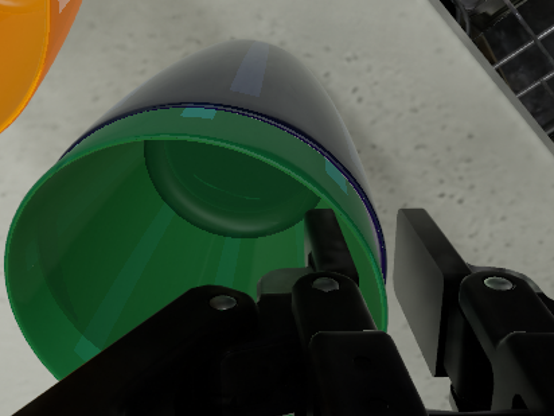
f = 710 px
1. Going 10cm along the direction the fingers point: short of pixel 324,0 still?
Nope.
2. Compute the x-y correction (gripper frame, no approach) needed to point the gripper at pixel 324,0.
Left by 0.6cm and up by 5.2cm.
